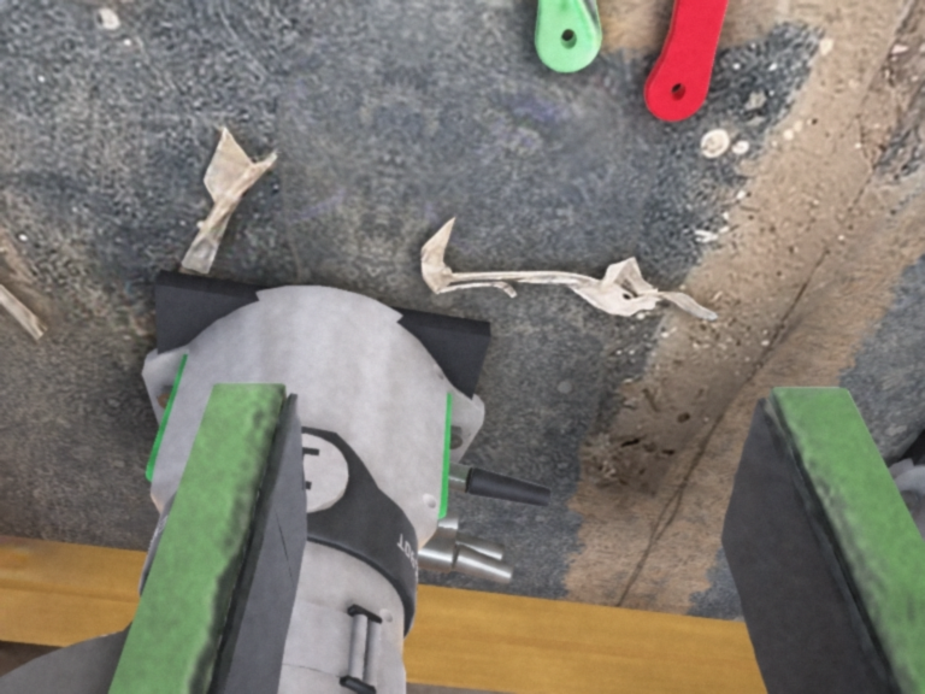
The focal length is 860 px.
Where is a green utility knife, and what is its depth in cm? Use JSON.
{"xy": [582, 11], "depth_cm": 33.9}
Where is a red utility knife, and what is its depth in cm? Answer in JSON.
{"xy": [693, 74], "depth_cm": 35.5}
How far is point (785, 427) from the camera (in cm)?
7.9
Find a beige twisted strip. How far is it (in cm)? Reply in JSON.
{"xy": [623, 289], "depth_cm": 43.4}
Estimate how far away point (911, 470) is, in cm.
51.2
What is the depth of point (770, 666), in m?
0.081
